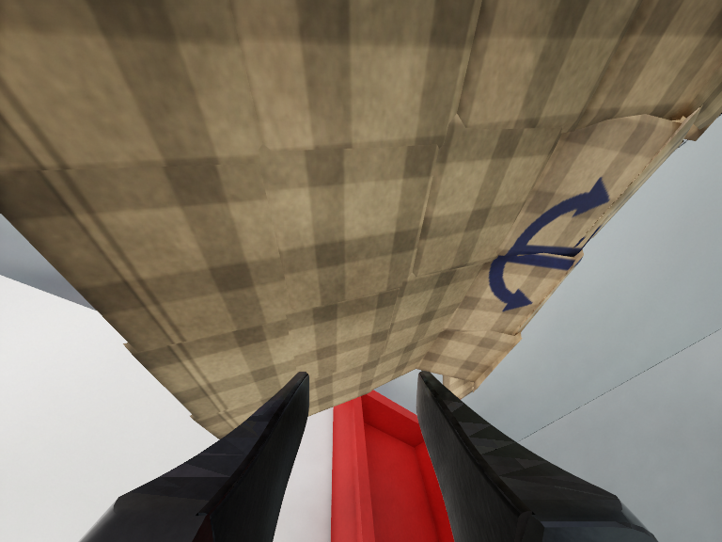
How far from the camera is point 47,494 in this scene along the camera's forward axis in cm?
19.4

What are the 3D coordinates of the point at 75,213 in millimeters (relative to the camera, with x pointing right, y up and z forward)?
(-83, 17, 67)

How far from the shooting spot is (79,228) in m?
0.069

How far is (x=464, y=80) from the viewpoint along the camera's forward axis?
3.30 inches

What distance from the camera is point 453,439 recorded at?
0.238 feet

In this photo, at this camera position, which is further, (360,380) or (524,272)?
(360,380)

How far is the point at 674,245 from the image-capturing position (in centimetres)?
49.2

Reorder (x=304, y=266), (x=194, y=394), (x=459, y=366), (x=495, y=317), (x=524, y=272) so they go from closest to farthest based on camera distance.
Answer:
(x=304, y=266) < (x=194, y=394) < (x=524, y=272) < (x=495, y=317) < (x=459, y=366)

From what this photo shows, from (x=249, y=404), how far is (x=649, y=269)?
805 millimetres

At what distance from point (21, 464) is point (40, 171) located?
0.311 metres

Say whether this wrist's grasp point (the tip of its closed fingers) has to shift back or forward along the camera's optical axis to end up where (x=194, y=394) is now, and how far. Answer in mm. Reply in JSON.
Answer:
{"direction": "forward", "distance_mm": 23}

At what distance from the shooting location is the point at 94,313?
304 mm

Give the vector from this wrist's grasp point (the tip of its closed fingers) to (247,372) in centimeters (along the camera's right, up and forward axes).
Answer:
(-7.0, -0.3, 2.8)

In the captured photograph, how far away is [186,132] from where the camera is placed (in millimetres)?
65

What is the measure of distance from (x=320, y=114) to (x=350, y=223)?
0.136 feet

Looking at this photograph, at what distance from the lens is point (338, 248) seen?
0.108m

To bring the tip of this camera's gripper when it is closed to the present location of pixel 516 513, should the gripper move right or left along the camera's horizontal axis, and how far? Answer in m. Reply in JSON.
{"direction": "right", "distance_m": 0.028}

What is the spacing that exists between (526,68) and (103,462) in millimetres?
436

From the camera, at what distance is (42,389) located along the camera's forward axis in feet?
0.756

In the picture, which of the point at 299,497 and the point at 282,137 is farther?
the point at 299,497

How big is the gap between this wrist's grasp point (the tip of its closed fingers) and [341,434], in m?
0.390

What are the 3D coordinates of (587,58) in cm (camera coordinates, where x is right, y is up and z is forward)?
(9.3, 8.7, 9.4)

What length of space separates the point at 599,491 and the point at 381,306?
0.356ft

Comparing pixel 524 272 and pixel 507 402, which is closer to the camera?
pixel 524 272

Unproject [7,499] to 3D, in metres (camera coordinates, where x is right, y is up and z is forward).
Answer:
(-0.279, -0.180, 0.181)

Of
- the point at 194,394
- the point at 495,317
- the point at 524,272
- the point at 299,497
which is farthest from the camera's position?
the point at 299,497

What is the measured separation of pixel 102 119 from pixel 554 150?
0.184m
